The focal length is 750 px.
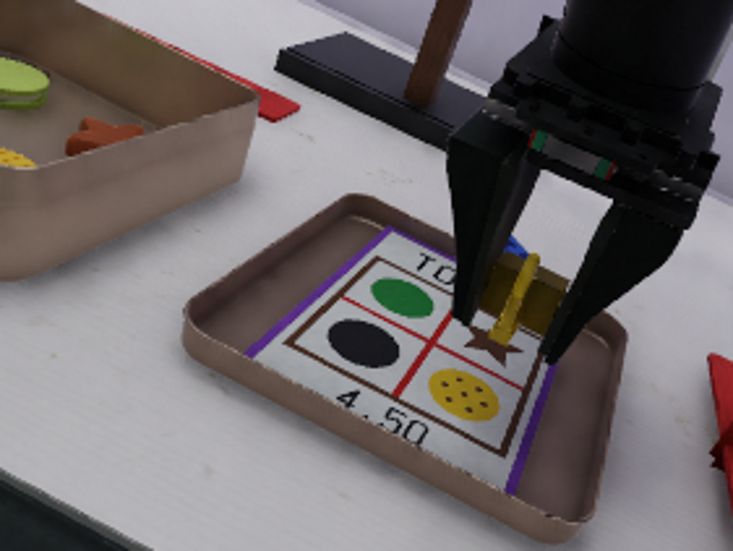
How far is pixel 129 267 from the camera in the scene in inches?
14.57

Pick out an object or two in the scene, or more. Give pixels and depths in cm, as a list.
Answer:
- brown tin lid (575,473): 33.6 cm
- stand (416,84): 64.8 cm

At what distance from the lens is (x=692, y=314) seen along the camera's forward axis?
524 millimetres

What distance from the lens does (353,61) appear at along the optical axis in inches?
27.52

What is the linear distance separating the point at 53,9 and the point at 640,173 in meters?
0.40

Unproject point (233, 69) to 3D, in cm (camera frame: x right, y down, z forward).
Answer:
(-10.6, -16.9, 63.8)

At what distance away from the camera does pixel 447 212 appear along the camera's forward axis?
53.6cm

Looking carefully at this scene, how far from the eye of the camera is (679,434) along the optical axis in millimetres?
390

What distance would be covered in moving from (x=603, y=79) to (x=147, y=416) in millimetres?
206

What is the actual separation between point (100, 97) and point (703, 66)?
1.268 ft

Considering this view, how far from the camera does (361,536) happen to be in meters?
0.28

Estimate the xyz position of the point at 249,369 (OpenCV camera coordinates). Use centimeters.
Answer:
(-4.6, 3.8, 31.5)

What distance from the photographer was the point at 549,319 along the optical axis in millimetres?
296

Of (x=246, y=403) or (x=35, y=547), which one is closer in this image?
(x=35, y=547)

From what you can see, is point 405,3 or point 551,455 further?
point 405,3

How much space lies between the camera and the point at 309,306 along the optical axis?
378 mm

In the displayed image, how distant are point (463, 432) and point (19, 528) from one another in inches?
6.69

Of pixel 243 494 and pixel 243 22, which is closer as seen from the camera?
pixel 243 494
